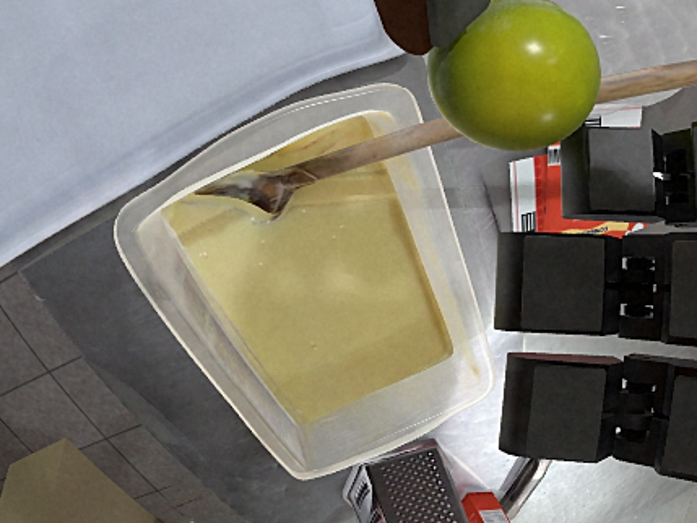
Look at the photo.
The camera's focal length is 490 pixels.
Depth to the long wooden spoon at 330,164, please. Round it. Answer: 28 cm
Of the point at 327,481 and the yellow green lime at 530,101, which sits deeper in the scene? Answer: the point at 327,481
I want to know how far the point at 367,385 is from the camera. Round it. Answer: 40 cm
How far does the point at 660,423 lie from the point of view of this shot? Round it. Answer: 11 cm
Depth reading at the point at 358,390? Round it. Answer: 40 cm
Does the point at 610,416 appear closer to the camera than the point at 233,72 in this picture? Reply YES or NO. Answer: YES
Check: the point at 587,44 nearer than 5 cm to camera? Reply YES or NO. Answer: NO
